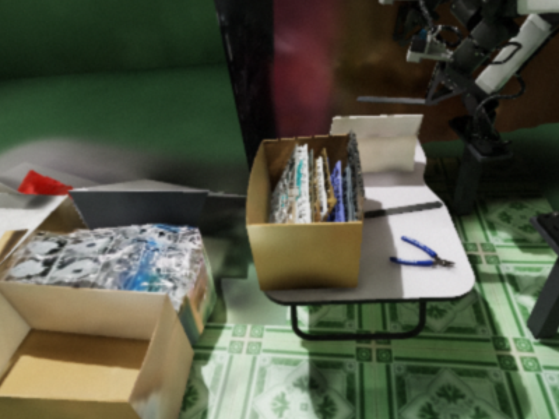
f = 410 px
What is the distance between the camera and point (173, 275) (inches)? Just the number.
38.5
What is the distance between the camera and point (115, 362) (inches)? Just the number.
37.3
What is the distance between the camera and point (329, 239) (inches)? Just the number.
27.8
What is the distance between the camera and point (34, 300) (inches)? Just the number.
37.6
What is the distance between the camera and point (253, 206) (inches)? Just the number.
31.7
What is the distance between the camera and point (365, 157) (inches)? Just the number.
40.7
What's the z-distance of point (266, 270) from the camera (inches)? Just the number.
29.9
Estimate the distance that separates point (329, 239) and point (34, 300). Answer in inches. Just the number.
28.5
